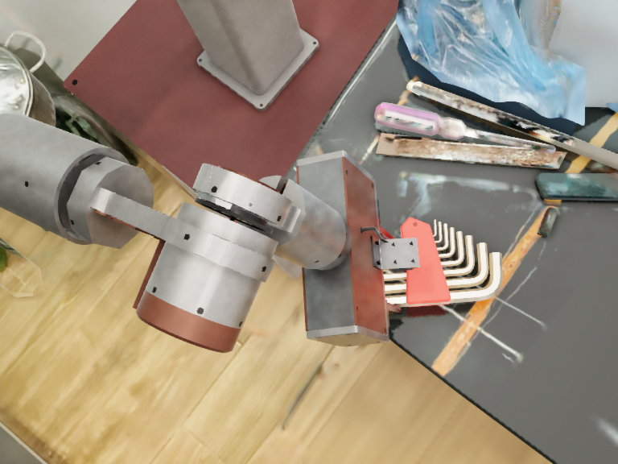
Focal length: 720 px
Of the spot at pixel (168,128) and the flat file at (404,146), the one farther from the camera is the spot at pixel (168,128).
distance from the blue plastic bag at (493,46) to the long thin rod at (601,158) is roughly 16 centimeters
From the viewpoint of this photo, the purple handled screwdriver at (410,118) is 79 centimeters away.
Depth-wise, of the long thin rod at (601,158) and the spot at pixel (28,114), the nearer is the long thin rod at (601,158).
The camera is separated from the dark phone at (593,187) by 76 centimeters.
The segment joining the flat file at (404,146) and the dark phone at (593,187) has a length of 20 centimeters.
The direct distance between the purple handled screwdriver at (410,118) and the spot at pixel (168,128) works out to 73 centimeters.
Between the spot at pixel (191,55) and the blue plastic bag at (493,46), the object deeper in the scene is the spot at pixel (191,55).
